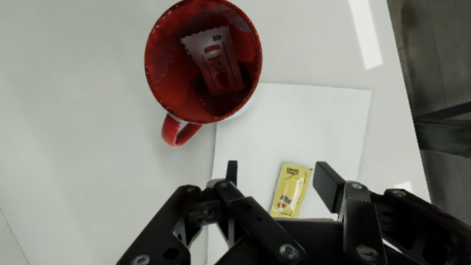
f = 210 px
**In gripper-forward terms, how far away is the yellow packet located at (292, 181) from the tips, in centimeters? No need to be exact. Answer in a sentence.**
The forward distance from the fingertips along the approach axis to the yellow packet located at (292, 181) is 8 cm.

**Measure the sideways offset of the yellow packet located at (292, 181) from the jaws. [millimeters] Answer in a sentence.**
Measured left/right from the fingertips, the yellow packet located at (292, 181) sits 41 mm to the right.

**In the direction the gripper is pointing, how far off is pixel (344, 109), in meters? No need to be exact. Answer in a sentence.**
Depth-wise, along the approach, pixel (344, 109) lies in front of the fingers by 0.10 m.

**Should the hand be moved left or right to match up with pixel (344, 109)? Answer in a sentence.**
From the hand's current position, pixel (344, 109) is to the right.

